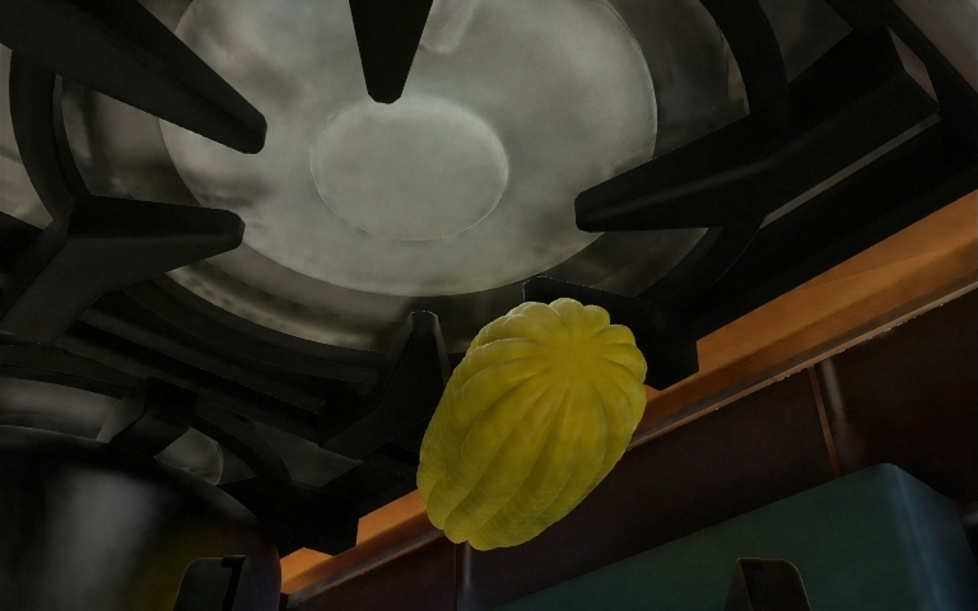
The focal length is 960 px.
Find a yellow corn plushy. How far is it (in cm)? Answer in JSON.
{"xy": [484, 455], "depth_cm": 14.2}
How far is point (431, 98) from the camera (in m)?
0.140
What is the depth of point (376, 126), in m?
0.141
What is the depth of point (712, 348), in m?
0.234
